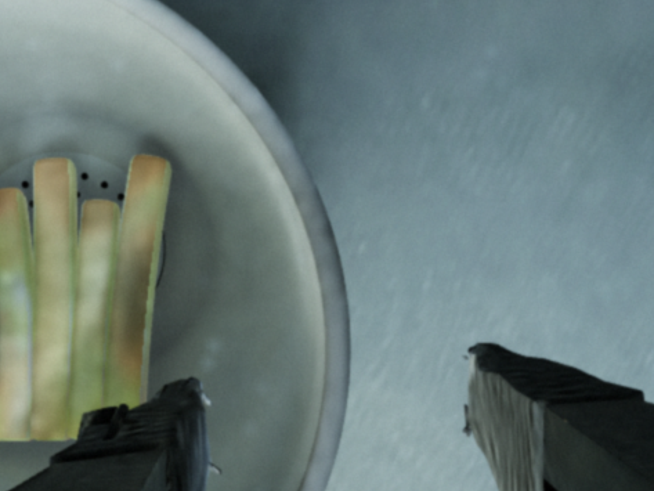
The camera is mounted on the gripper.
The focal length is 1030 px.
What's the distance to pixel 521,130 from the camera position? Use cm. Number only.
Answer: 26.2
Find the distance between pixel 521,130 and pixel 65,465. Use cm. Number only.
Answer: 17.6
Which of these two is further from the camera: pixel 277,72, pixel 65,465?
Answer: pixel 277,72
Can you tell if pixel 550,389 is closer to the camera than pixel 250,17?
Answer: yes
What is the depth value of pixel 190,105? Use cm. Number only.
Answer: 22.7
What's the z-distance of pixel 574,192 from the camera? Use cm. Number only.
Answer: 26.5
